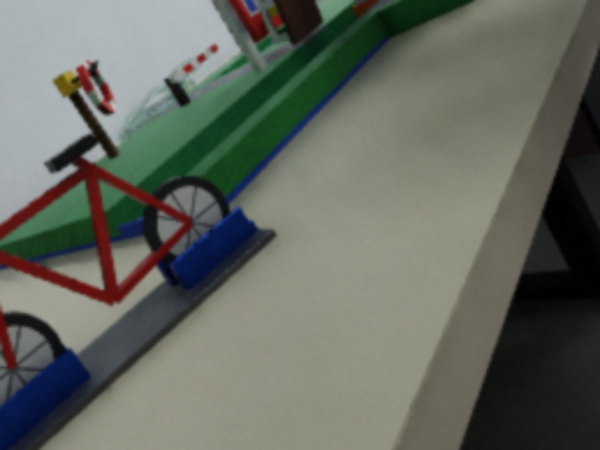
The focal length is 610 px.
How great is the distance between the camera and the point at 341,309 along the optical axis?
0.683 feet

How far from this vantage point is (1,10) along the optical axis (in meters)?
0.916

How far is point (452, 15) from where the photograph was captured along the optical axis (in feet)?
1.616

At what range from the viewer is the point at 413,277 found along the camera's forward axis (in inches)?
8.06

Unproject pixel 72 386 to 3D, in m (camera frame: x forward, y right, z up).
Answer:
(0.241, -0.095, -0.066)

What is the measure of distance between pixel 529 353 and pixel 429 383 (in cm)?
125.1

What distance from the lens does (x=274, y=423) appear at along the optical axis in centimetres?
17.5

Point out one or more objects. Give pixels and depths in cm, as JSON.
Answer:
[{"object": "bicycle", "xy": [186, 219], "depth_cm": 27.9}, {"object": "canal board", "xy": [228, 112], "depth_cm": 51.3}, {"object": "bike rack", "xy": [49, 386], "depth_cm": 23.6}]

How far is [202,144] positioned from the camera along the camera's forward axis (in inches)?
19.12

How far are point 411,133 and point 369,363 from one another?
0.165 metres

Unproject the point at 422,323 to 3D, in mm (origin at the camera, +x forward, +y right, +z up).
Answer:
(182, 31, -26)

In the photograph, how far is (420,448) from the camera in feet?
0.528

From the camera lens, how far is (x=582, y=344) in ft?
4.267
